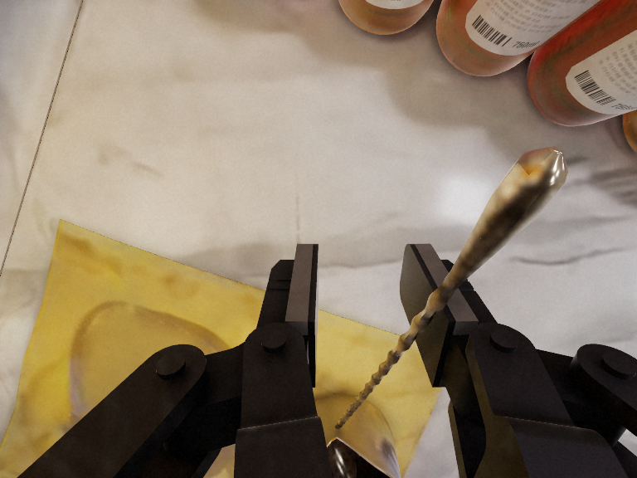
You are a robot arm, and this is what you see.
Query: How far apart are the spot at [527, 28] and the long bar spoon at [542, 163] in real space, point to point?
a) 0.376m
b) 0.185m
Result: b
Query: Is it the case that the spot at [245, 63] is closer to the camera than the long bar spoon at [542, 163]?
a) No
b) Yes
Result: a
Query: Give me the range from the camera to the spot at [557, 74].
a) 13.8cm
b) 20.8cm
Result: b
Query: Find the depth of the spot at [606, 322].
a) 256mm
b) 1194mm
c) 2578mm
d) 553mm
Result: a
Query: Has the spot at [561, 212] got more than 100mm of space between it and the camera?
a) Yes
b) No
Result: a
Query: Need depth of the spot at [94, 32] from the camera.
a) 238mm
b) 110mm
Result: a
